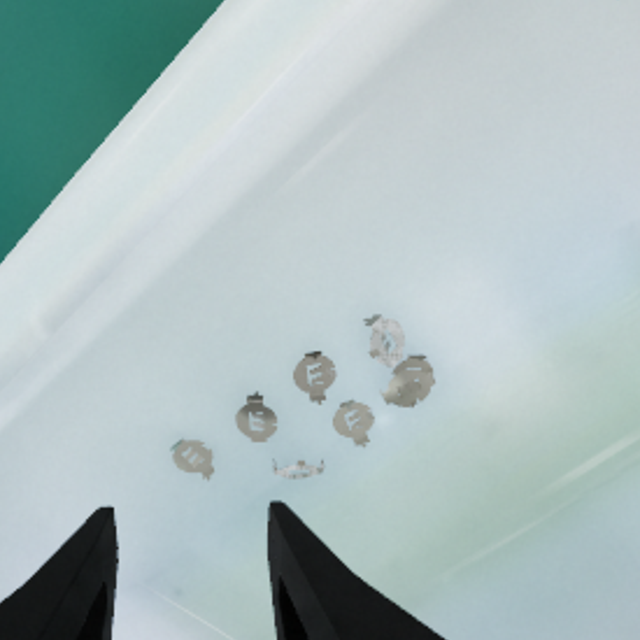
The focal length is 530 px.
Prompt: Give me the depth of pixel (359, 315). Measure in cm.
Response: 21.8 cm.

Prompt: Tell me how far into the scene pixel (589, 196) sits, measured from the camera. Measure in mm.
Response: 222 mm.

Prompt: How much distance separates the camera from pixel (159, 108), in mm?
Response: 90 mm.

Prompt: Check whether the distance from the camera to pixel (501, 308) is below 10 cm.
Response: Nope.

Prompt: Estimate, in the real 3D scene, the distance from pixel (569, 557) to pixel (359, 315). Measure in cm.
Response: 15.4 cm.

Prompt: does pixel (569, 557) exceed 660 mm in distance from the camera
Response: Nope.

